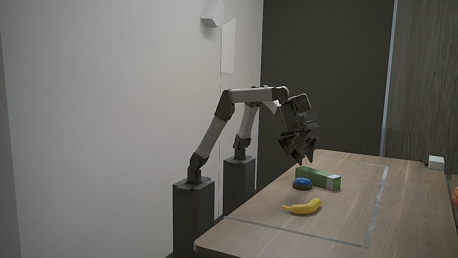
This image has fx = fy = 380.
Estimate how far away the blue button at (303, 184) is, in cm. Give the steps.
Physical span ≈ 8.5 cm
Opposite edges: (292, 184), (311, 184)
Span in pixels = 311 - 292 = 19 px
Depth = focal length · physical span / span in pixels = 380 · 8.5 / 19 = 170.0 cm
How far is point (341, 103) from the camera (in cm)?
344.8
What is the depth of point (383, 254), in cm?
109.1
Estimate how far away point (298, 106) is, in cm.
151.7
